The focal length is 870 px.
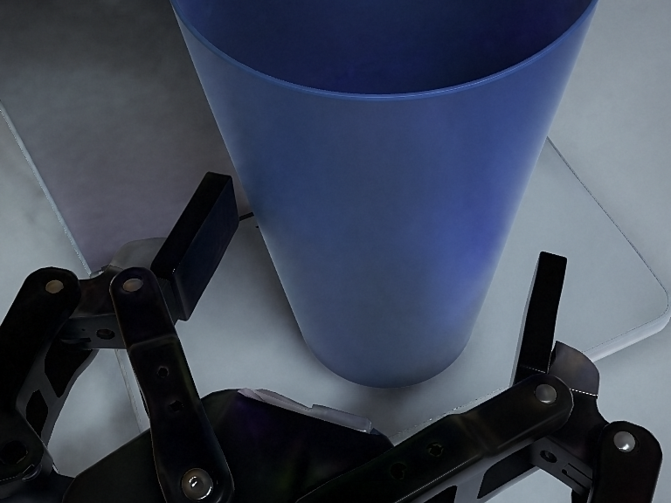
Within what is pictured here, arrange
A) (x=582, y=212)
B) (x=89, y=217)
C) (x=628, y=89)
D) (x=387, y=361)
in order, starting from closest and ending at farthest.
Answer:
(x=387, y=361)
(x=89, y=217)
(x=582, y=212)
(x=628, y=89)

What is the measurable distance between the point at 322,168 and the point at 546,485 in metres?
0.162

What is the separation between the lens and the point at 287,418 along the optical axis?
190mm

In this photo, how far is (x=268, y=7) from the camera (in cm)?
21.9

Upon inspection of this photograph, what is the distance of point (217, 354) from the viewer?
0.287 meters

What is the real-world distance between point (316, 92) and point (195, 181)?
149 mm

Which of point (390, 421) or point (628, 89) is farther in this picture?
point (628, 89)

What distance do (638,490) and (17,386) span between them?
133 mm

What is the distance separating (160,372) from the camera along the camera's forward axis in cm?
18.9

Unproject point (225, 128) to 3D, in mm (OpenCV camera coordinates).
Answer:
(-23, -26, 183)

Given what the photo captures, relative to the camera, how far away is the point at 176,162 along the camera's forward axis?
280 millimetres

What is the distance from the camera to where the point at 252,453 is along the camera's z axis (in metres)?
0.185

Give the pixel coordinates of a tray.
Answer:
(651,328)

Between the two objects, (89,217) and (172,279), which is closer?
(172,279)

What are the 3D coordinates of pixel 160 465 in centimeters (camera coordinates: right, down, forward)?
(-3.5, 4.3, 17.5)

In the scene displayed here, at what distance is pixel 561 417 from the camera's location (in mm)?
187

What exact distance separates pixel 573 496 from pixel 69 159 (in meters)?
0.170

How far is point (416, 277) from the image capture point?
8.17 inches
